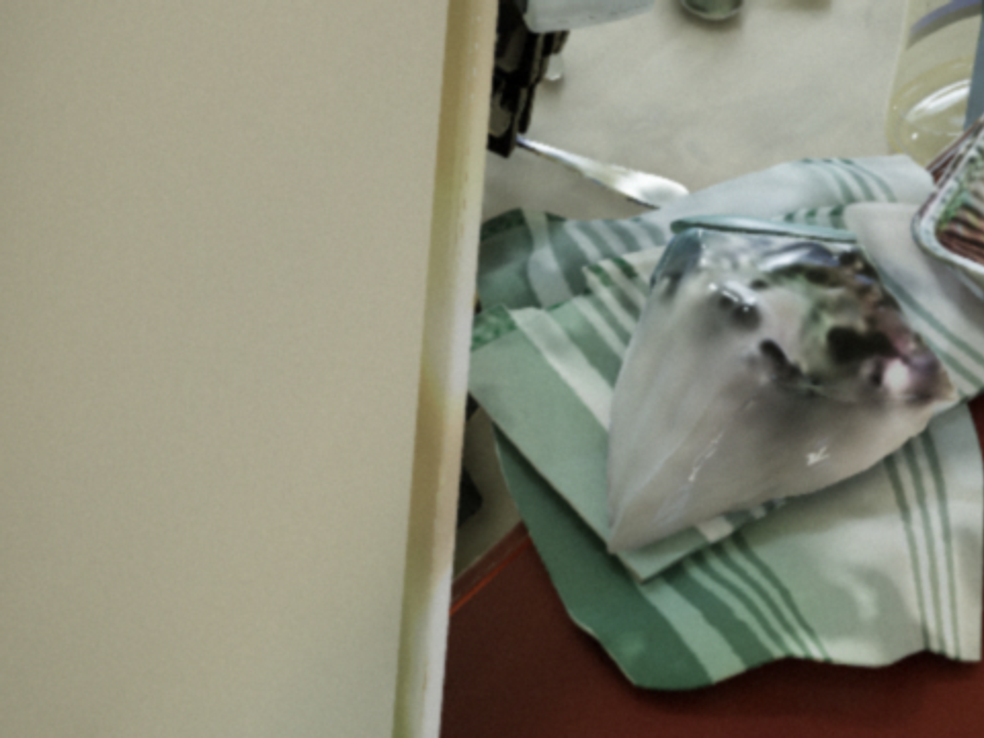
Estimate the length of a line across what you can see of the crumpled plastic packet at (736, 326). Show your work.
Physical span ≈ 13.6 cm
Edge pixels: (701, 215), (791, 495)
Span in pixels = √((791 - 701)² + (495 - 215)²) = 294 px
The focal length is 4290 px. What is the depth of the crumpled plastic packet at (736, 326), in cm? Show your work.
Distance from the camera = focal length × physical span / span in pixels = 4290 × 13.6 / 294 = 198.4 cm
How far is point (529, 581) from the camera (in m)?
1.888
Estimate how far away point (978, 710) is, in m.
1.862
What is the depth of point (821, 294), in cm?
192.7
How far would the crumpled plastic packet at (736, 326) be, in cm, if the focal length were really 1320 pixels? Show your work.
Distance from the camera = focal length × physical span / span in pixels = 1320 × 13.6 / 294 = 61.1 cm
